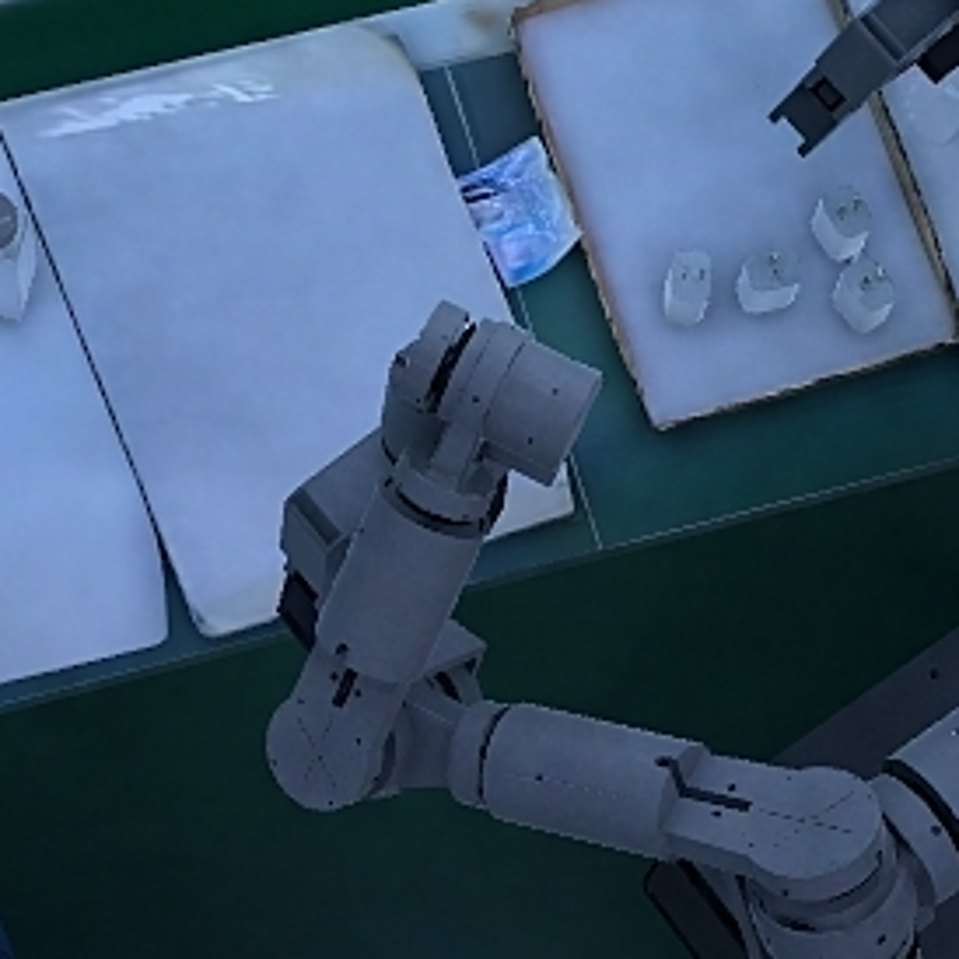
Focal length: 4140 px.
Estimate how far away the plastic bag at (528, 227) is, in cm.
321.6
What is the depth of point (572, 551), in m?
3.03
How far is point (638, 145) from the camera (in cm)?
312.7
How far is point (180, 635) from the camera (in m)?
2.98
